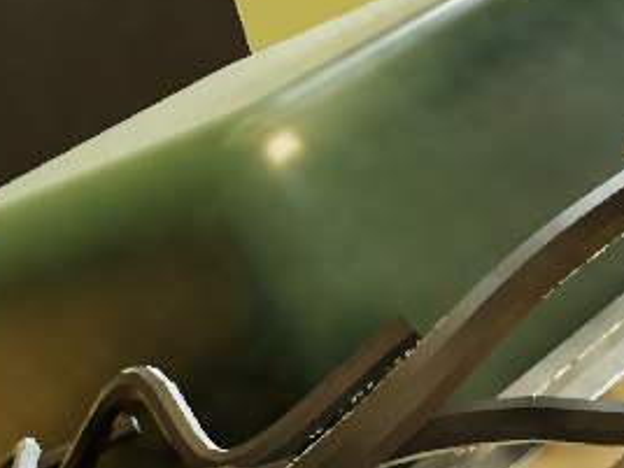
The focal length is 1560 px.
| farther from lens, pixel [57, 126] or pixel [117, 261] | pixel [57, 126] |
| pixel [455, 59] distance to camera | 15.0 inches |
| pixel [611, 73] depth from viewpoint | 16.2 inches |
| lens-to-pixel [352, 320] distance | 13.9 inches |
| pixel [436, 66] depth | 14.9 inches |
